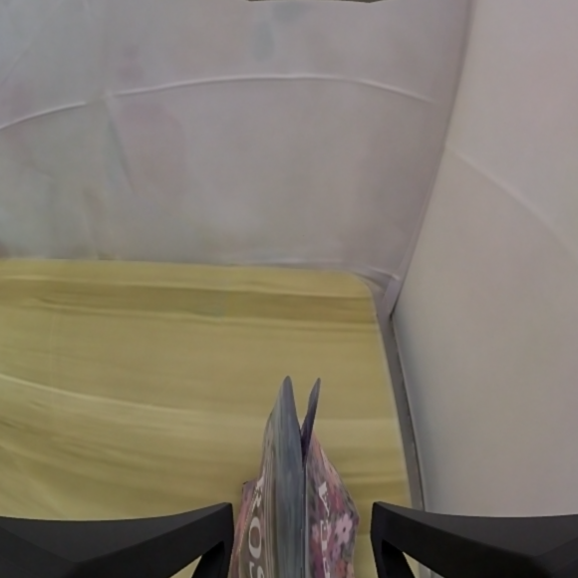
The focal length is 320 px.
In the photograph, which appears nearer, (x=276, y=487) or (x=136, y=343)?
(x=276, y=487)

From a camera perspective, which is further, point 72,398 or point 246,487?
point 72,398

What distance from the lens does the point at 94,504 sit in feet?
0.538

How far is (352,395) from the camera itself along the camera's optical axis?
251mm

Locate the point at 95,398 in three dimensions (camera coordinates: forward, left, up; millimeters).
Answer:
(228, 163, -90)

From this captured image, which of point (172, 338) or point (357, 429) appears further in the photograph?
point (172, 338)

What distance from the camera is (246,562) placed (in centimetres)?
10.0

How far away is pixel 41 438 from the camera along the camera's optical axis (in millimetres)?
191

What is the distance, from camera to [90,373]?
9.64 inches

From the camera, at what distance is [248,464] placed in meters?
0.204

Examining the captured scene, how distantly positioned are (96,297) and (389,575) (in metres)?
0.355

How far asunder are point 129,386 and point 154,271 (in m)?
0.150

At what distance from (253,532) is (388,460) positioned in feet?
0.460

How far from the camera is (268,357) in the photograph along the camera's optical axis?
275 mm

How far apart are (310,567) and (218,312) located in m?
0.255

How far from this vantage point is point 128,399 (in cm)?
23.2

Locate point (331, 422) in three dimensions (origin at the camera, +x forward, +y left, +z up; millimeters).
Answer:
(232, -32, -102)
